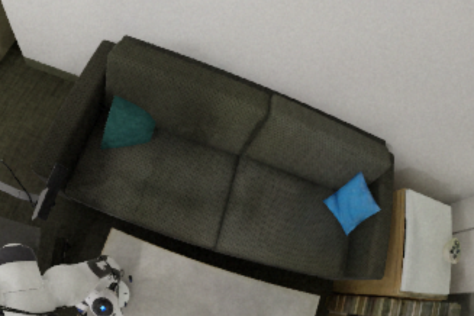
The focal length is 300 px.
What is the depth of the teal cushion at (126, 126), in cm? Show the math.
Actual size ≈ 23.3 cm
Edge pixels: (106, 121), (152, 134)
Size in the image = sqrt((152 - 106)^2 + (134 - 121)^2) = 48 px
Distance = focal length * actual size / size in the image = 300 * 23.3 / 48 = 145.6 cm
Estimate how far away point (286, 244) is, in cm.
144.1
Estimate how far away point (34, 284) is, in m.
0.506
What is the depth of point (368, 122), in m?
1.456
